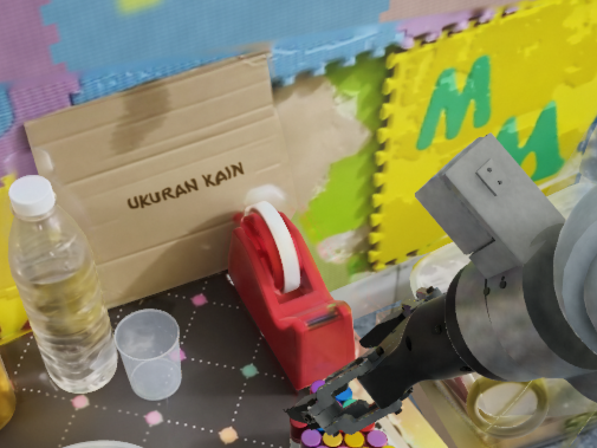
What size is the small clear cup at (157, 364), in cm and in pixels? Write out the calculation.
Physical size ≈ 8.4 cm
Edges: (137, 311), (170, 395)
Apparent size = √((170 - 137)² + (395 - 311)²) = 90 px
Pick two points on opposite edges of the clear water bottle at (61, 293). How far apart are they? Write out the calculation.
Physical size ≈ 6.5 cm
Edges: (22, 304), (100, 284)
Apparent size = √((100 - 22)² + (304 - 284)²) = 81 px
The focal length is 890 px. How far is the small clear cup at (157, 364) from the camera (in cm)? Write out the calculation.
Distance from the camera = focal length · physical size / apparent size = 890 · 8.4 / 90 = 83.1 cm
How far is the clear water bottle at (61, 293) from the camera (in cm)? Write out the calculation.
Distance from the camera = focal length · physical size / apparent size = 890 · 6.5 / 81 = 71.4 cm
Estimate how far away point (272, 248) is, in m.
0.788
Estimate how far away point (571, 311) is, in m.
0.392
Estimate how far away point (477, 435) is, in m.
1.019
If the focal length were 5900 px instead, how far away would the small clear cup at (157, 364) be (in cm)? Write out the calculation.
Distance from the camera = focal length · physical size / apparent size = 5900 · 8.4 / 90 = 550.7 cm
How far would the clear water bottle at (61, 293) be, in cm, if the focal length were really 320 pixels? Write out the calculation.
Distance from the camera = focal length · physical size / apparent size = 320 · 6.5 / 81 = 25.7 cm
